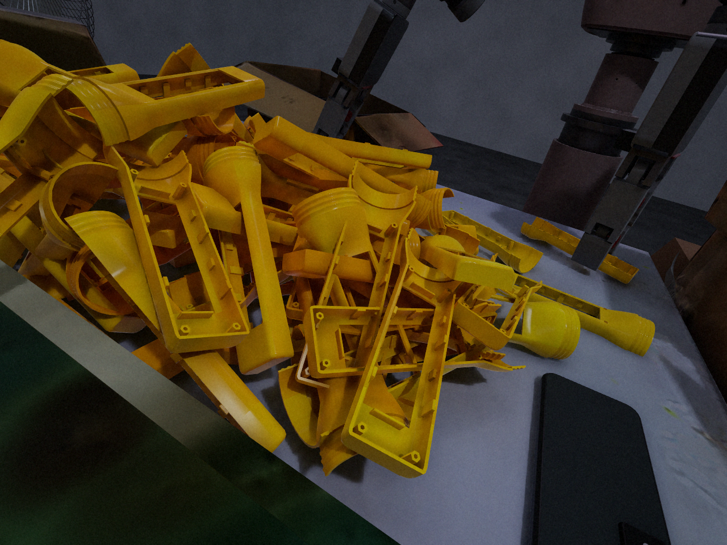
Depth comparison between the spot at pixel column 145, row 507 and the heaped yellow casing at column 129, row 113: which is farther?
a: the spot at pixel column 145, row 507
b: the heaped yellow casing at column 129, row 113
b
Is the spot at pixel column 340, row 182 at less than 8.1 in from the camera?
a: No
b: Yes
a
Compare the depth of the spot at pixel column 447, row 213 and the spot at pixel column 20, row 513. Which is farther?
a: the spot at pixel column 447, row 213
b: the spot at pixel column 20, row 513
a
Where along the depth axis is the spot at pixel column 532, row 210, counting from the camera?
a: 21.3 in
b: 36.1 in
b
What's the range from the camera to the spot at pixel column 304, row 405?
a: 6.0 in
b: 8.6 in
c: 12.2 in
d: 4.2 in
b
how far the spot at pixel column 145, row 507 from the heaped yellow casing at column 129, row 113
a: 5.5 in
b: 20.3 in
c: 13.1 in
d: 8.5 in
d
